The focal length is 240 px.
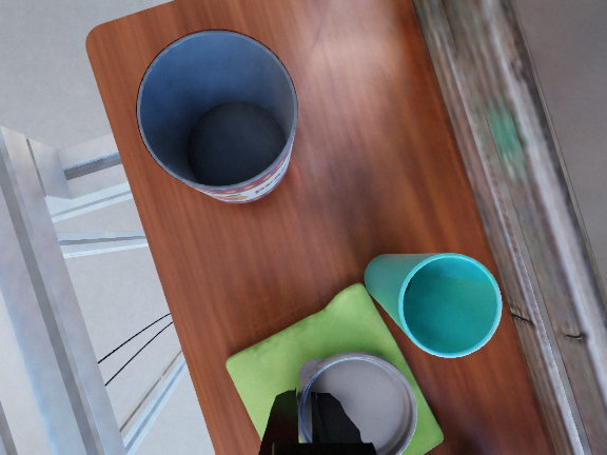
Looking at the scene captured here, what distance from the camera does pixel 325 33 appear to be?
149 millimetres

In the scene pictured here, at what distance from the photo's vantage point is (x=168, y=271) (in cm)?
13.6

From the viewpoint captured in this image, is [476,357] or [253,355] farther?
[476,357]

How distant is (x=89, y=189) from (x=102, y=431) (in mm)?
148

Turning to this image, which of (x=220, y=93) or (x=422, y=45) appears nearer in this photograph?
(x=220, y=93)

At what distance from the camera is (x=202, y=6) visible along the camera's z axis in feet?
0.455

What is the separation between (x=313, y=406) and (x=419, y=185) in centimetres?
13.9

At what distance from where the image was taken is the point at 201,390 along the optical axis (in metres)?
0.138

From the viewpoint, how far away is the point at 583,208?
0.118m

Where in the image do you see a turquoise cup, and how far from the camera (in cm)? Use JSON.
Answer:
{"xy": [439, 311], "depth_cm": 12.6}

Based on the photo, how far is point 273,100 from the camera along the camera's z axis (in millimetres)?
124

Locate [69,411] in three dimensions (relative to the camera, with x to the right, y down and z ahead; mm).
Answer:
(-119, 92, 105)

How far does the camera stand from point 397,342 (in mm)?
155

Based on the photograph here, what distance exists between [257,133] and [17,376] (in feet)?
0.546

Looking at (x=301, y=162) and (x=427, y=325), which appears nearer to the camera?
(x=427, y=325)

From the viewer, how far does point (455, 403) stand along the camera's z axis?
0.523 ft

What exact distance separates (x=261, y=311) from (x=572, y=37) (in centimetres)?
18.4

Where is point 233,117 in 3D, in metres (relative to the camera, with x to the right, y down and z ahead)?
(-0.044, -0.067, 0.138)
